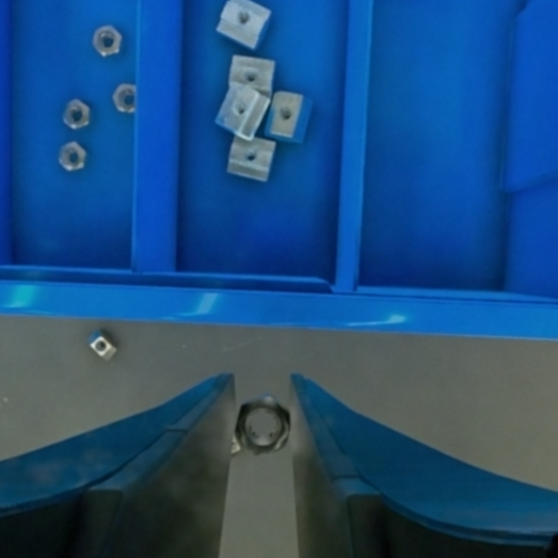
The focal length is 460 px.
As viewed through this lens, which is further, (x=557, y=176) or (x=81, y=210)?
(x=81, y=210)

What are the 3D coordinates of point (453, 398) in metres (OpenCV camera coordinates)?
(0.089, 0.061, 0.232)

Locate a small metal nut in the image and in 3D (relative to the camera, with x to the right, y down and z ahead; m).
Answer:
(89, 120), at (-0.091, -0.076, 0.222)

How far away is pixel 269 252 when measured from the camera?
227 millimetres

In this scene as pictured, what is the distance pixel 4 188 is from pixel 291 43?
15.5 cm

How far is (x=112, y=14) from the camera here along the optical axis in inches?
8.87

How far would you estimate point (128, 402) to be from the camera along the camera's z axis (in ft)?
0.775

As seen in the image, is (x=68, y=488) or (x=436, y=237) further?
(x=436, y=237)

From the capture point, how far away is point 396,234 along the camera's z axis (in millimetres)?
225

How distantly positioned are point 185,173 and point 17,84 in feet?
0.304

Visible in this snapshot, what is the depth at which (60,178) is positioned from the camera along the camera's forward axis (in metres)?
0.228

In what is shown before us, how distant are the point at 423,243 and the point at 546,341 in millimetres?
81

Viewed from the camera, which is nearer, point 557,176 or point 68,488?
point 68,488

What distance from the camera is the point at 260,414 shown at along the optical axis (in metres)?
0.235

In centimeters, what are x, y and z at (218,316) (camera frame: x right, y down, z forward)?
(-2.0, 1.2, 14.7)

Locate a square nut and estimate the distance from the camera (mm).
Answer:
[230,109], 208 mm

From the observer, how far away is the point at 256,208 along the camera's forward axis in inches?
8.92

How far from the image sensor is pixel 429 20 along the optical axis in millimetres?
222

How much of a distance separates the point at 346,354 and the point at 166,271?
0.322ft

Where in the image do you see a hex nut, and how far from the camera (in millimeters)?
(283, 425), 105 millimeters
